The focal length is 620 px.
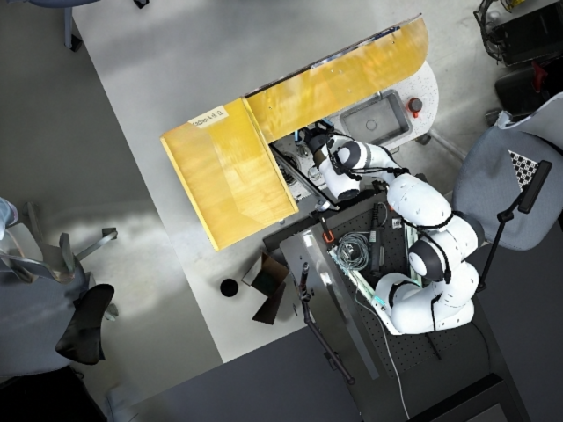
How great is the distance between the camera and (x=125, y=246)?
281.9 centimetres

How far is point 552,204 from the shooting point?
8.691ft

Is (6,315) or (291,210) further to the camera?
(6,315)

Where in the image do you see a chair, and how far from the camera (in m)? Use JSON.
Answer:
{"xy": [39, 305], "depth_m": 2.219}

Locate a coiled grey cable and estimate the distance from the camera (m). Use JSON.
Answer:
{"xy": [340, 247], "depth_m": 2.179}

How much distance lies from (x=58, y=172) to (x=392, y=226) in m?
1.495

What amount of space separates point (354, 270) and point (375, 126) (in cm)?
61.8

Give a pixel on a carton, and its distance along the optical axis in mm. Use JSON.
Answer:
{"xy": [266, 280], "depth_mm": 2783}

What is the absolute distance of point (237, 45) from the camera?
285.2 centimetres

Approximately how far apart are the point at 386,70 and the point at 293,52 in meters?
1.021

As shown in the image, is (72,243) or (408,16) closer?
(72,243)

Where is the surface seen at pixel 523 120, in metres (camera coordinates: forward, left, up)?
(2.335, -0.907, 0.337)

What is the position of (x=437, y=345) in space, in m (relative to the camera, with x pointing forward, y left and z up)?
(2.312, -0.578, -0.497)

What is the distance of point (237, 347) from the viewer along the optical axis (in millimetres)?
2918

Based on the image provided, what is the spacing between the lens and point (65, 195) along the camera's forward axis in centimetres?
276.9

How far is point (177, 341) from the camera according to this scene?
287.5 centimetres

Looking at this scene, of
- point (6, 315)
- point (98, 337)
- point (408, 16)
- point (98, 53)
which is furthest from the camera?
point (408, 16)

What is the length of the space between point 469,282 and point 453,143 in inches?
60.38

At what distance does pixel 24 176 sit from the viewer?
2.739m

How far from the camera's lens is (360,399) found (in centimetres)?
228.6
